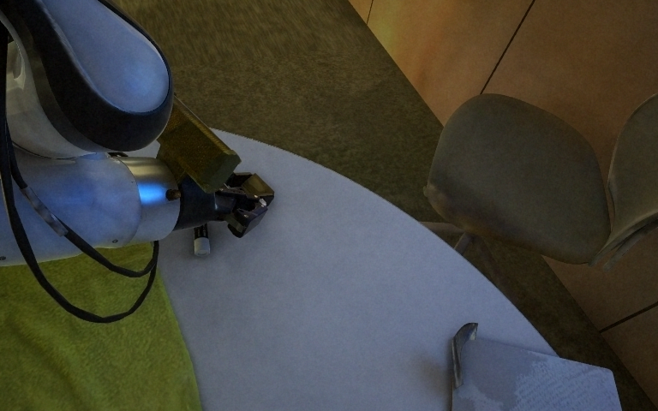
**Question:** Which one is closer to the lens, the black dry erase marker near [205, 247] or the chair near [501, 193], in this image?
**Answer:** The black dry erase marker.

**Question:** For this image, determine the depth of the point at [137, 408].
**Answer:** 0.420 meters.

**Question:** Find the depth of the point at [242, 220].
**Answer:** 0.484 meters.

